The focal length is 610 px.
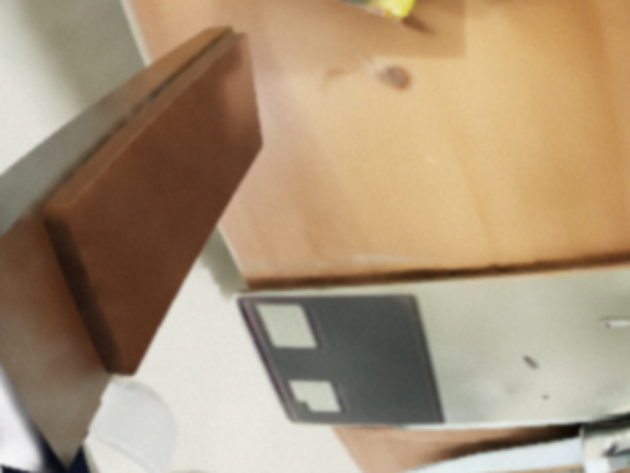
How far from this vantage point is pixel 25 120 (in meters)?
0.396

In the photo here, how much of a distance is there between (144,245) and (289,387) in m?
0.147

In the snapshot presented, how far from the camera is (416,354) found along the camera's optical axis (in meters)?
0.181

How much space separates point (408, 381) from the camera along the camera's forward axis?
0.188 meters

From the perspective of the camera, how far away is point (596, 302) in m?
0.157

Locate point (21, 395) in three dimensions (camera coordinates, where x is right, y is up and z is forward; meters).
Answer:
(-0.025, -0.013, 0.046)

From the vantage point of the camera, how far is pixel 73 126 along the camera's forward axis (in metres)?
0.062

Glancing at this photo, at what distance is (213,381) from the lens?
1.642 feet

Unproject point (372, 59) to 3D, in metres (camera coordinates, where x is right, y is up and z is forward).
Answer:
(0.013, 0.041, 0.137)

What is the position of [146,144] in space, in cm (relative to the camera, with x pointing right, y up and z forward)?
(-1.8, 0.9, 6.2)

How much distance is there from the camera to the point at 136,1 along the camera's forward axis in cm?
14.0

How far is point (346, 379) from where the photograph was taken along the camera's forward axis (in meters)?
0.193

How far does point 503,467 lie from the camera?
0.202 metres
